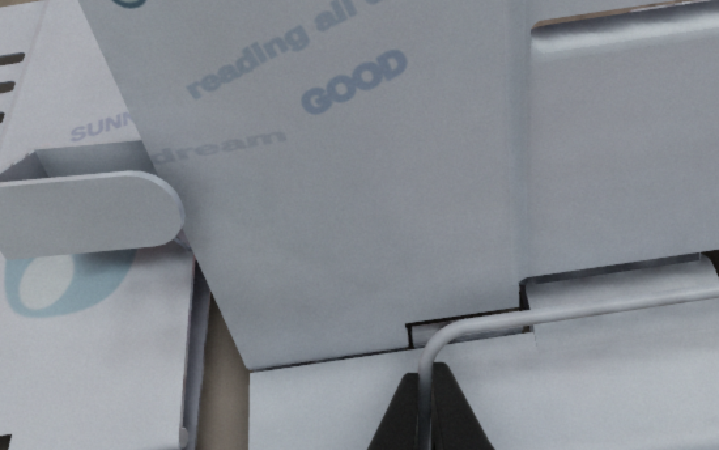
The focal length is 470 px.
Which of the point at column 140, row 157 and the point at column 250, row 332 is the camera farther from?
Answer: the point at column 250, row 332
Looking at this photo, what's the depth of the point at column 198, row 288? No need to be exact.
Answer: 16 cm
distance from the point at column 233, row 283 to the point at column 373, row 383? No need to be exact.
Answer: 5 cm
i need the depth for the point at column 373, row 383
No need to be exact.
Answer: 13 cm
